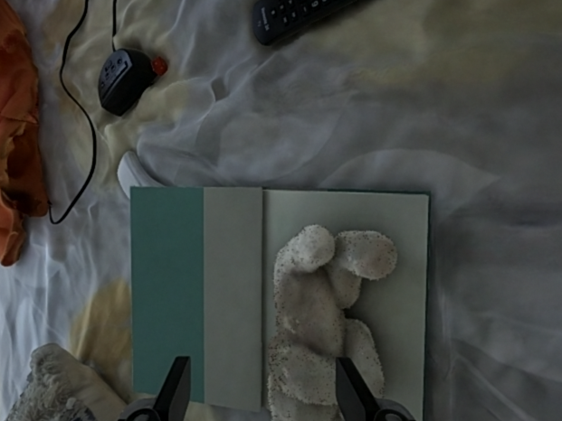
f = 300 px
Does reaching the white plush toy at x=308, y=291 mean moving the hand left or right? Right
The black controller at x=117, y=80 is the target. How far do I shift sideways and vertically to align in inches? Left by 7.5 inches, up by 9.4 inches
Find how much the white plush toy is above or below the end effector axis, per the wrist camera. In inches, please. Up by 0.4 inches
From the tips of the fingers, how far forward along the approach axis is the white plush toy in inches? 3.3 inches
which direction should the robot hand go, and how much, to face the surface at x=438, y=169 straight on
In inches, please. Right by 6.3 inches, up by 4.3 inches
Give the depth of the surface at x=438, y=169 relative to the camera. In inches, please. 10.3 inches
